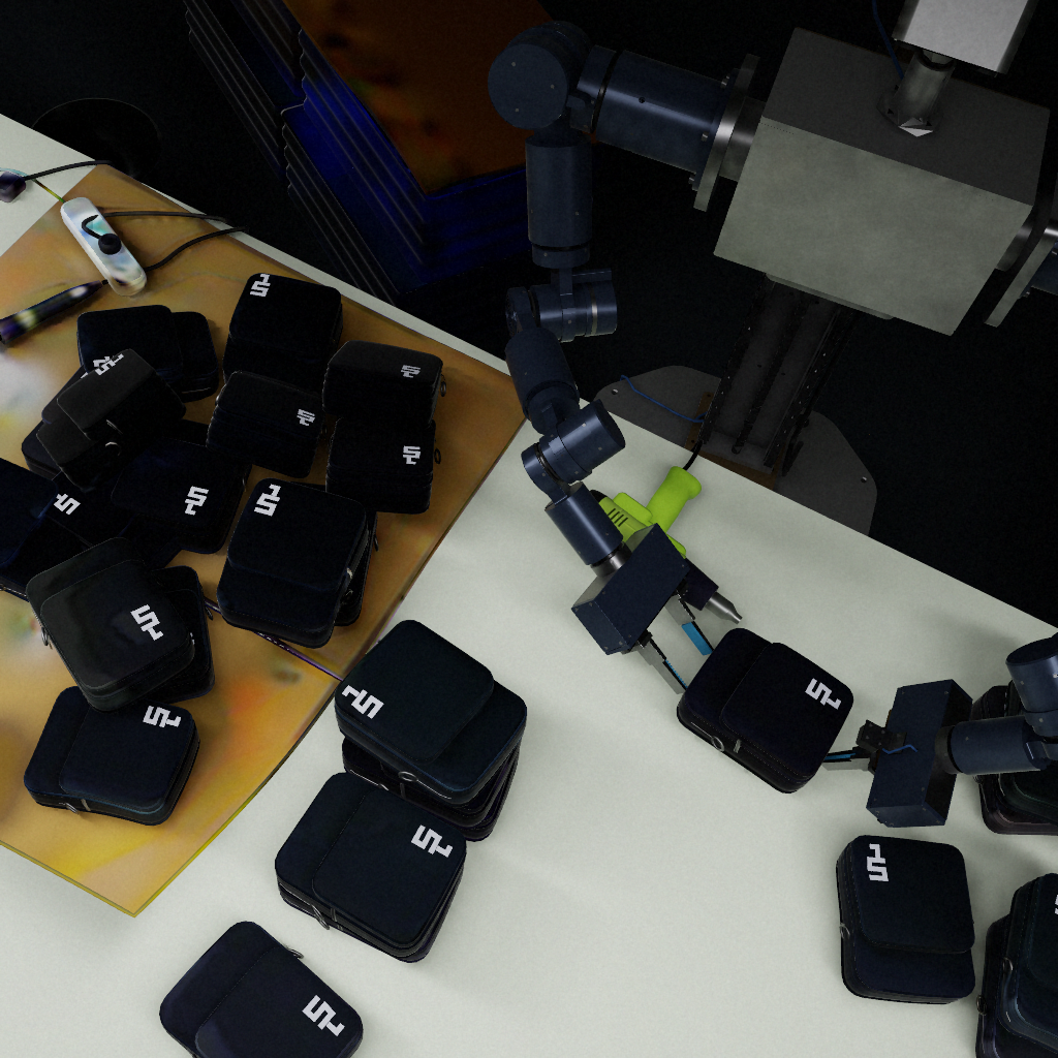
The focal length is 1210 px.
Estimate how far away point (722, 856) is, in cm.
143.7
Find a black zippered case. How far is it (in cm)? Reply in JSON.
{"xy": [113, 640], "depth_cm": 134.1}
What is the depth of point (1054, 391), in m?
2.88
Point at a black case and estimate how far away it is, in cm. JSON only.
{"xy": [365, 381], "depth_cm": 155.3}
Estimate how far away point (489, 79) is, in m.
1.34
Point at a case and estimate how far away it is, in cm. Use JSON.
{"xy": [353, 871], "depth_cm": 124.0}
